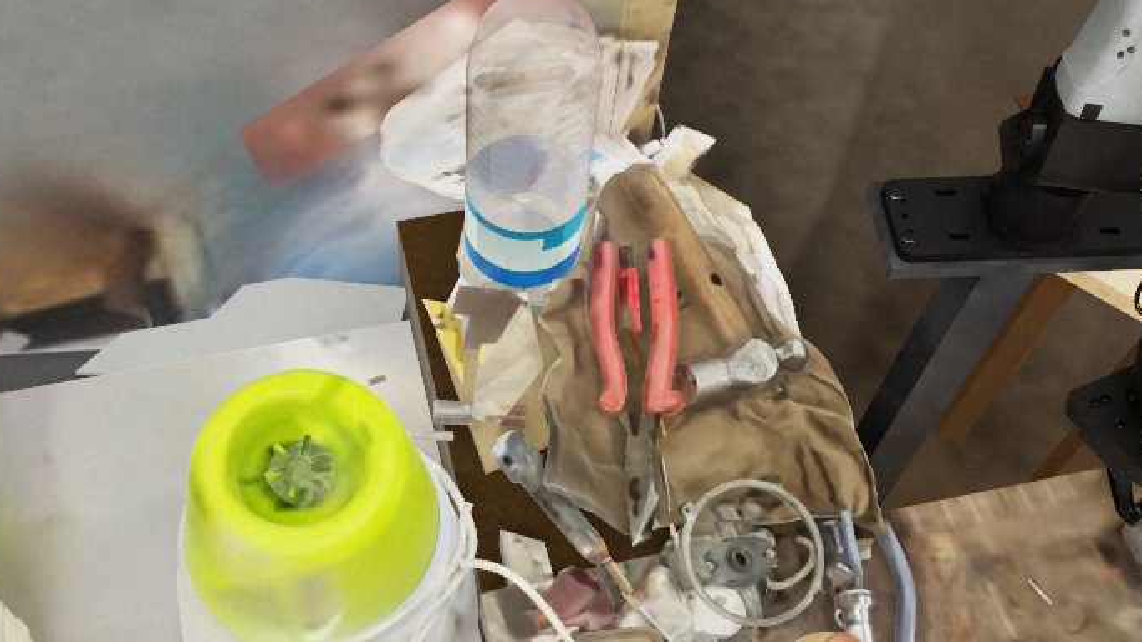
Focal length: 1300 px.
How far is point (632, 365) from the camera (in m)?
0.868
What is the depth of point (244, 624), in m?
0.729
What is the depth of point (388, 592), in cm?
72.5
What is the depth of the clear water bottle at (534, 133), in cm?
79.2
